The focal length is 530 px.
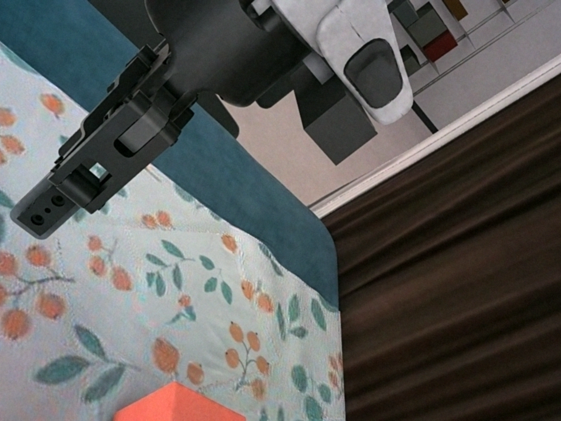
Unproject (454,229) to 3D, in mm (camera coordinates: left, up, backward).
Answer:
(-231, -25, -705)

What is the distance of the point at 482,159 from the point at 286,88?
703 millimetres

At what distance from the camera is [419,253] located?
72.1 centimetres

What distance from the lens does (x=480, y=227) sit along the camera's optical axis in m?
0.679

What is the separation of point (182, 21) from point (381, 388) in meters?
0.572

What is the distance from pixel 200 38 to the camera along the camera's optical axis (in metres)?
0.231

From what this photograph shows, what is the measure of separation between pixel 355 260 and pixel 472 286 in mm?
192

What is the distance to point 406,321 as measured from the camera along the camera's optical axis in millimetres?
689

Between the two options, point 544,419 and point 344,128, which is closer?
point 344,128

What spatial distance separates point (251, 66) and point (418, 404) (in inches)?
21.02

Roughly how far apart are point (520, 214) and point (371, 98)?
1.553ft

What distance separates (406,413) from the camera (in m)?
0.647

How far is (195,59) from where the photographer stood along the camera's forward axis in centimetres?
23.5

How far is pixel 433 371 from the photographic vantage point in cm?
64.6

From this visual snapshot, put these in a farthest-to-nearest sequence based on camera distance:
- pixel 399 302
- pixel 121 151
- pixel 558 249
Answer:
pixel 399 302 > pixel 558 249 > pixel 121 151

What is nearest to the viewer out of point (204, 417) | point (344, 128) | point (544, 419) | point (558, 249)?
point (344, 128)

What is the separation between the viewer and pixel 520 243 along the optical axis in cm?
63.7

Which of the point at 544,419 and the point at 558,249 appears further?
the point at 558,249

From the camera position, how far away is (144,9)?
4.308 ft

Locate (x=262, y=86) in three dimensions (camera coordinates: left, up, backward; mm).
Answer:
(9, 61, -257)

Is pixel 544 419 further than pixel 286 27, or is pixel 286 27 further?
pixel 544 419

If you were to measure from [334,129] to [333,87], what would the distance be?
0.024 metres

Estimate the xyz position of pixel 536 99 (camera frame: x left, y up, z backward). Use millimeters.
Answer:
(-360, 157, -750)
